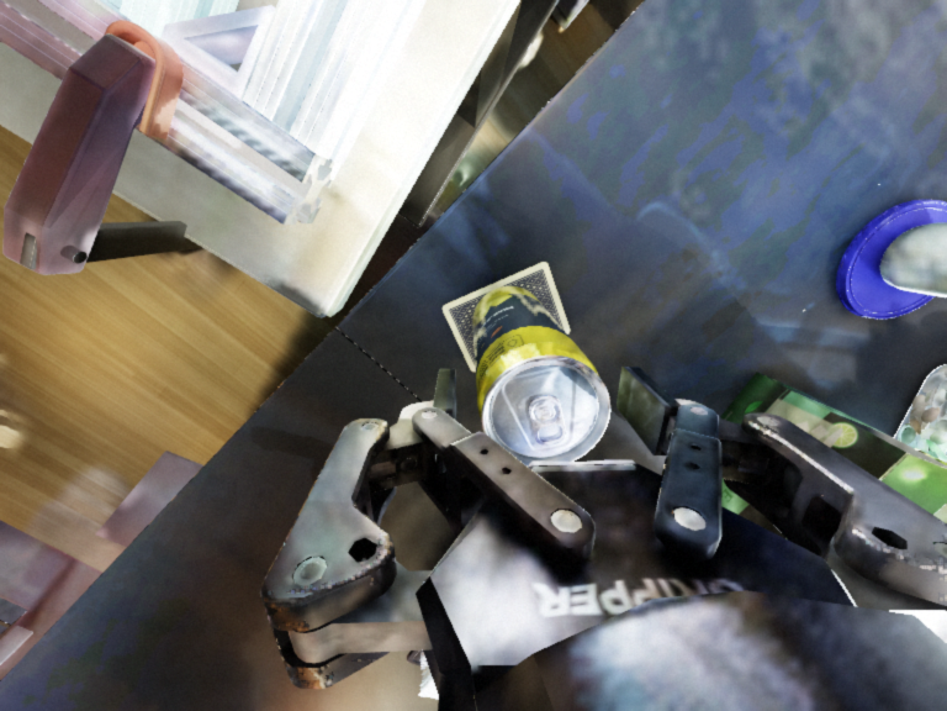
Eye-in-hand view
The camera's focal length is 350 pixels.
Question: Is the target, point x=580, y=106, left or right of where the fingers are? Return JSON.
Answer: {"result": "right"}

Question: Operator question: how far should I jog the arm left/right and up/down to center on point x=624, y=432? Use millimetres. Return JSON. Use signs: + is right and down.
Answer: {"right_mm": 114, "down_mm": 115}

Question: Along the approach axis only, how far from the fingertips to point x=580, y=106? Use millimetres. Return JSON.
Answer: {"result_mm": 119}

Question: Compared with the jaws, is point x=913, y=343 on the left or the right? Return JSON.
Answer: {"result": "right"}

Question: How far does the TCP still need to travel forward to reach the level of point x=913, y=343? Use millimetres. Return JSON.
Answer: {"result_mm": 117}

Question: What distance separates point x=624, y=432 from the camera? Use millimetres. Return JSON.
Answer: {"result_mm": 326}

